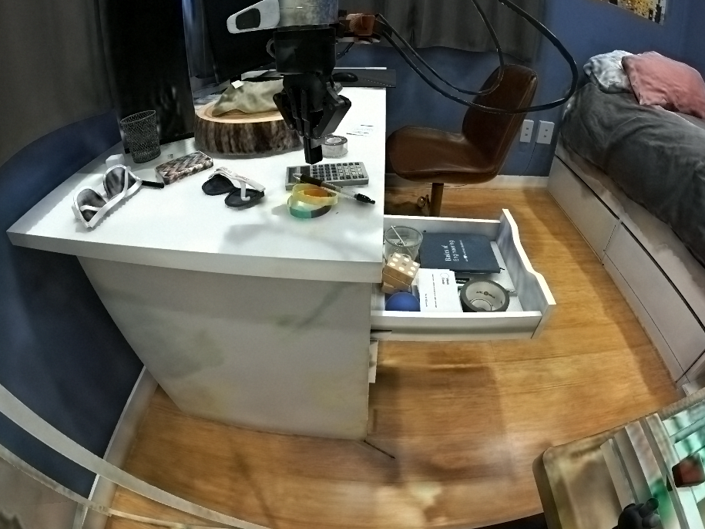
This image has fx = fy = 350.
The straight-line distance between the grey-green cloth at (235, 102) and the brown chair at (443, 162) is 87 cm.
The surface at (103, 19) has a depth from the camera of 49 cm.
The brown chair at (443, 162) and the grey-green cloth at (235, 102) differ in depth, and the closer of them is the grey-green cloth.
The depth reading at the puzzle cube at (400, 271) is 62 cm.
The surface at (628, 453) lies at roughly 17 cm from the camera.
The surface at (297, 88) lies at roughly 38 cm from the camera.
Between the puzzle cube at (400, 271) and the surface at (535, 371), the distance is 80 cm.
